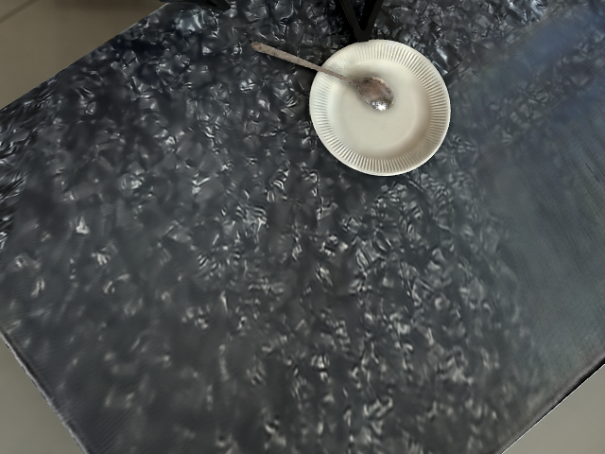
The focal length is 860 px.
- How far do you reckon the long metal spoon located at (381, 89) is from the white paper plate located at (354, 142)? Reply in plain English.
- My estimate is 3.0 inches.
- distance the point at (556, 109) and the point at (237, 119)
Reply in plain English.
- Around 16.7 inches, point to point.
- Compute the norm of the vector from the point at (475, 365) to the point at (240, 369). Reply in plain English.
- I get 11.4 inches.
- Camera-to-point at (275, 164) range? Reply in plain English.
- About 42.7 inches.
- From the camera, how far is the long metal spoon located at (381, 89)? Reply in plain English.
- About 43.3 inches from the camera.
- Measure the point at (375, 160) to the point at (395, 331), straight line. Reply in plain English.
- Roughly 8.5 inches.
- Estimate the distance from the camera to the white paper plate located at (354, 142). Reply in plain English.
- 43.3 inches.
